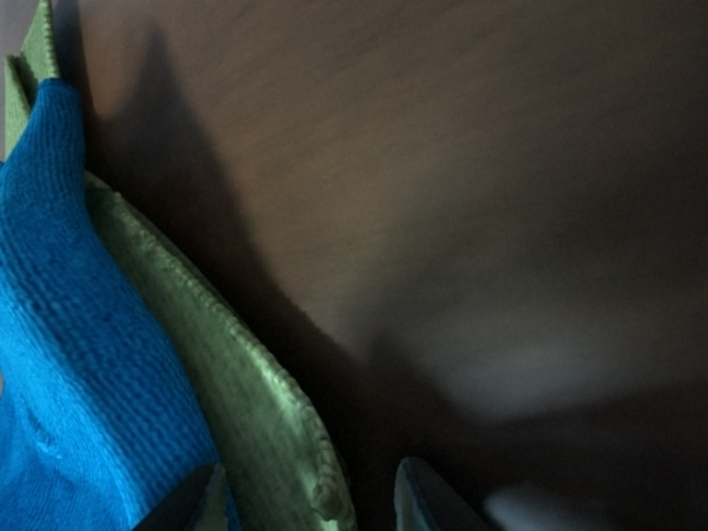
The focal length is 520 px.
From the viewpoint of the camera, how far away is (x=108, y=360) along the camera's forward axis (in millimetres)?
105

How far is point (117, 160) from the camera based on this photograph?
0.173 metres

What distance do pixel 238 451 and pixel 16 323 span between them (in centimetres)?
5.3

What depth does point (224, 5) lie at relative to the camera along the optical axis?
0.407ft

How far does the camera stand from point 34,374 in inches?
5.81

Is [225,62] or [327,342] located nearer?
[327,342]

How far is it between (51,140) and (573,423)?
0.130 meters

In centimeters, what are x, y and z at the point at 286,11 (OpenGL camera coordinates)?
(-1.4, 5.3, -10.8)

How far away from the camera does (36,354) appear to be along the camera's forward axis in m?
0.105

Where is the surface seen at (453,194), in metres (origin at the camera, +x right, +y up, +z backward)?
(0.016, 0.011, -0.082)

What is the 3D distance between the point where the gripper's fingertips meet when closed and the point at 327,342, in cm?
2.8

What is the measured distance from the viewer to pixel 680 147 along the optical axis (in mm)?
60

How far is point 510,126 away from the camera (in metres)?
0.075

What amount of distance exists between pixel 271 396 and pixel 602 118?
74 millimetres

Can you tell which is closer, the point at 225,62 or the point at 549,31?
the point at 549,31

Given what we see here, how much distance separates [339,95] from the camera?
0.323 feet

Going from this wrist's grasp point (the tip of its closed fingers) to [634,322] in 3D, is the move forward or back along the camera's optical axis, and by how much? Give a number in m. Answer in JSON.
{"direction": "back", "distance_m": 0.022}

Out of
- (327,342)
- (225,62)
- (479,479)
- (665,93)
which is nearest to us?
(665,93)

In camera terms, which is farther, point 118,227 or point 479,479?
point 118,227

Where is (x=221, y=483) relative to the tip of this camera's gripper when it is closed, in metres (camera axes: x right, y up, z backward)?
(-0.014, 0.003, 0.004)

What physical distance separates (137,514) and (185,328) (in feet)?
0.138

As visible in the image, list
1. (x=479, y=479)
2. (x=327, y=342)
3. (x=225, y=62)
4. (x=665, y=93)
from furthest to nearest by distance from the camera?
(x=225, y=62) → (x=327, y=342) → (x=479, y=479) → (x=665, y=93)

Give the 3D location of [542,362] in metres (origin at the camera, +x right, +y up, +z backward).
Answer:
(0.026, -0.014, -0.073)

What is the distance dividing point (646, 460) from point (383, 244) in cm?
5.0

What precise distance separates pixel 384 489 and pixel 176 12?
0.425 ft

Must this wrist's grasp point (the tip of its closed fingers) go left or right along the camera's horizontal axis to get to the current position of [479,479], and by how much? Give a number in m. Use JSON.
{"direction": "right", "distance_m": 0.027}

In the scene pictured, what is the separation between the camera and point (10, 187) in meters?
0.122
